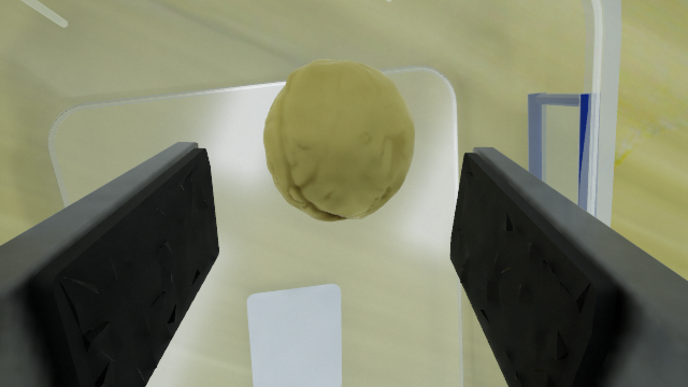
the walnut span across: 3.5 centimetres
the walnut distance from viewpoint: 8.1 centimetres
